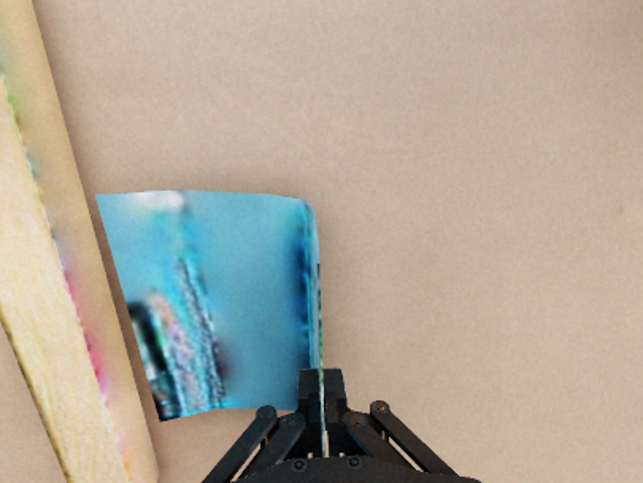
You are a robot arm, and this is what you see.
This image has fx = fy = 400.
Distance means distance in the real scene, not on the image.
est. distance the spot at pixel (302,131) to the spot at pixel (362,188): 3.5 cm
the spot at pixel (99,475) camera depth: 18.7 cm
distance the spot at pixel (556,226) to the spot at pixel (521,154): 3.8 cm
the spot at pixel (302,131) camera depth: 16.3 cm
estimated depth of the spot at pixel (73,80): 15.1 cm
the spot at pixel (362,188) depth from viewpoint: 17.2 cm
the spot at pixel (99,475) to the spot at pixel (505,367) dist: 21.1 cm
the spot at pixel (556,226) depth (from camera): 18.4 cm
